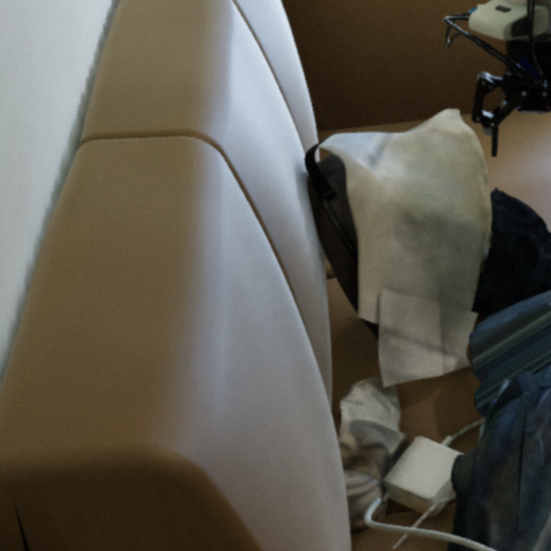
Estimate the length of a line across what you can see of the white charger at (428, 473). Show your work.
Actual size ≈ 7.7 cm
Edges: (404, 504), (449, 447)
Size in the image = sqrt((449 - 404)^2 + (504 - 447)^2) = 73 px
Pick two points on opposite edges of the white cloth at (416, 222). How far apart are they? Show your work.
Actual size ≈ 30.6 cm
Edges: (396, 132), (451, 370)
Size in the image = sqrt((451 - 396)^2 + (370 - 132)^2) = 244 px
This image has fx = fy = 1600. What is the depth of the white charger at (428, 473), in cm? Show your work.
Distance = focal length * actual size / size in the image = 1600 * 7.7 / 73 = 168.8 cm
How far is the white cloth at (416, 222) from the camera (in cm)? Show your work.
Distance = focal length * actual size / size in the image = 1600 * 30.6 / 244 = 200.7 cm
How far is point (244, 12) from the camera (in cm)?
214.4
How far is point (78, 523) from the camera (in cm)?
101.7
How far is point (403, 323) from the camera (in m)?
1.872
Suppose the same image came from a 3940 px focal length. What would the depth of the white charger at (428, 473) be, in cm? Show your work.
Distance = focal length * actual size / size in the image = 3940 * 7.7 / 73 = 415.6 cm
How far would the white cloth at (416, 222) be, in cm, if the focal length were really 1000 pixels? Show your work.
Distance = focal length * actual size / size in the image = 1000 * 30.6 / 244 = 125.4 cm
